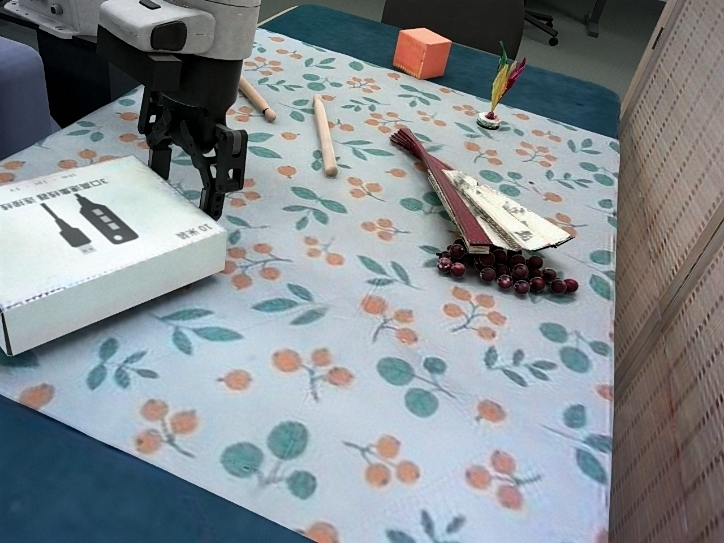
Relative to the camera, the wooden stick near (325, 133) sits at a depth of 90 centimeters.
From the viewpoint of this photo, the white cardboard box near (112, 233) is 56 centimeters away.
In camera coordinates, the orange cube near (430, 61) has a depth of 116 centimeters.
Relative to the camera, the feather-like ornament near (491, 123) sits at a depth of 104 centimeters.
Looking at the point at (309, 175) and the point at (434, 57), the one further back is the point at (434, 57).
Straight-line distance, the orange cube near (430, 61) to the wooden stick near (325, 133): 37 centimeters.
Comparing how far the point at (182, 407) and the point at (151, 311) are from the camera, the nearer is the point at (182, 407).
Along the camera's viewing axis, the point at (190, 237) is 58 centimeters out.
